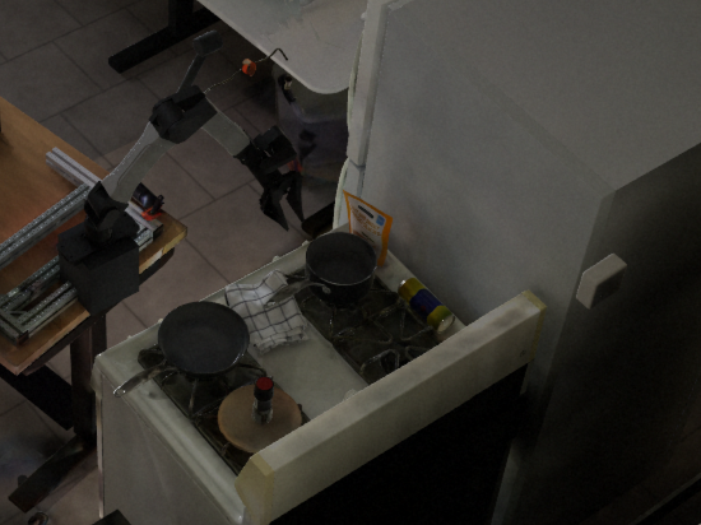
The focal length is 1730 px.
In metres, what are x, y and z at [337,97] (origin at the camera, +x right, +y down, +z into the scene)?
(-0.042, -0.506, 5.337)

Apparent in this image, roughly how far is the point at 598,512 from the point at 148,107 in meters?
2.022

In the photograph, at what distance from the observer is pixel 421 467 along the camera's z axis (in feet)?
12.504

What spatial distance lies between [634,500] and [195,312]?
5.199ft

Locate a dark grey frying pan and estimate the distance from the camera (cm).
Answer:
[203,329], 391.0 cm

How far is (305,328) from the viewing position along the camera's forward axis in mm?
3968

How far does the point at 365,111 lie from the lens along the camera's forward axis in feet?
13.257

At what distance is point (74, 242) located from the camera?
4.084 metres

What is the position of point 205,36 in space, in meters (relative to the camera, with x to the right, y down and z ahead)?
(-0.348, -0.544, 4.171)

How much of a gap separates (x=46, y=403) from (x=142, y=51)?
5.114ft

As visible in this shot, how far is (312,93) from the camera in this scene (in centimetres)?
533.8

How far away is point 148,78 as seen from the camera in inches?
228.96

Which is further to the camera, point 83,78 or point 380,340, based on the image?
point 83,78

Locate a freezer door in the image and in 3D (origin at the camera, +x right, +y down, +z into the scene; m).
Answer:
(380, 13), at (0.065, -0.546, 3.821)

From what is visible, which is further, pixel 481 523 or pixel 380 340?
pixel 481 523

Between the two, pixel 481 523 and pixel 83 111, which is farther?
pixel 83 111

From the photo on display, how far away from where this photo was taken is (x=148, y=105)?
573.1 cm

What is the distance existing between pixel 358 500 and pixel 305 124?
184.2cm

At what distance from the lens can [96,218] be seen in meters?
4.050
